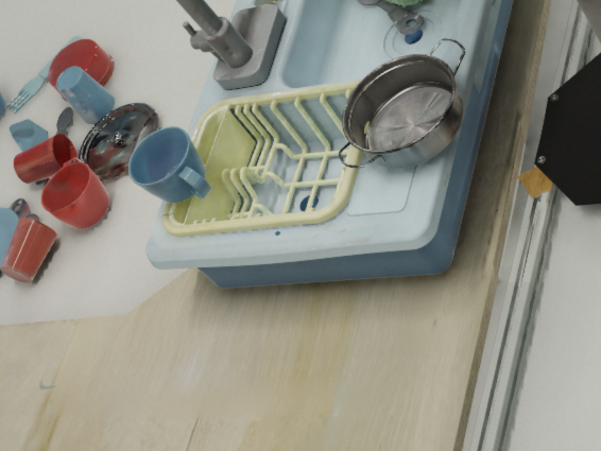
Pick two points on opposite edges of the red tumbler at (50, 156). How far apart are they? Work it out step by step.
Actual span ≈ 6.4 cm
Edges: (17, 174), (73, 145)
Span in the image = √((73 - 17)² + (174 - 145)²) = 63 px
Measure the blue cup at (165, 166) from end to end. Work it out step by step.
Actual span ≈ 6.5 cm
Edges: (149, 134), (182, 201)
Span in the image = √((182 - 149)² + (201 - 134)²) = 75 px
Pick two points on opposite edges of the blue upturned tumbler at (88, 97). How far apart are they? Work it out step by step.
Actual span ≈ 6.3 cm
Edges: (65, 68), (104, 116)
Span in the image = √((104 - 65)² + (116 - 68)²) = 62 px
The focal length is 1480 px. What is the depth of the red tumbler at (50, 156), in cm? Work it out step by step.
Distance = focal length × actual span / span in the image = 1480 × 6.4 / 63 = 150.3 cm
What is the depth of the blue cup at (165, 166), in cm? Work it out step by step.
Distance = focal length × actual span / span in the image = 1480 × 6.5 / 75 = 128.3 cm
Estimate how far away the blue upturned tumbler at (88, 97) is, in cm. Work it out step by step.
Distance = focal length × actual span / span in the image = 1480 × 6.3 / 62 = 150.4 cm
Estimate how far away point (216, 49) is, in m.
1.290
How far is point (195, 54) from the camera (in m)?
1.546
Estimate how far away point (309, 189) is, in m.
1.288
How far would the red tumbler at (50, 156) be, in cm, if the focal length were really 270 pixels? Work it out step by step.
Distance = focal length × actual span / span in the image = 270 × 6.4 / 63 = 27.4 cm
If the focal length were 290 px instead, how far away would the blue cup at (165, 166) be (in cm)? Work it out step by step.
Distance = focal length × actual span / span in the image = 290 × 6.5 / 75 = 25.1 cm
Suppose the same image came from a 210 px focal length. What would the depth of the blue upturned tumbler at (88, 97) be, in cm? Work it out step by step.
Distance = focal length × actual span / span in the image = 210 × 6.3 / 62 = 21.3 cm
